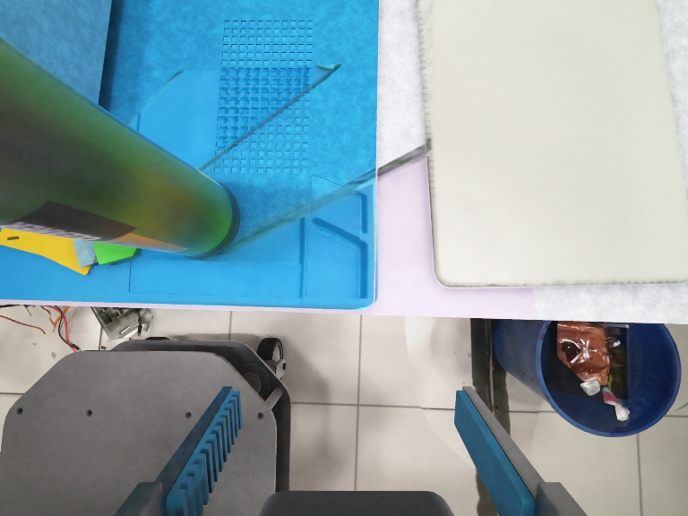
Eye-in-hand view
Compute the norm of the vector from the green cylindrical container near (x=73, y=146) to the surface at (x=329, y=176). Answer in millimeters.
153
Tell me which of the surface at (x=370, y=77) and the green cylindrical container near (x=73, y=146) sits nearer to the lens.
green cylindrical container near (x=73, y=146)
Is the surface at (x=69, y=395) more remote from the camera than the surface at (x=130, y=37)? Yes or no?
yes
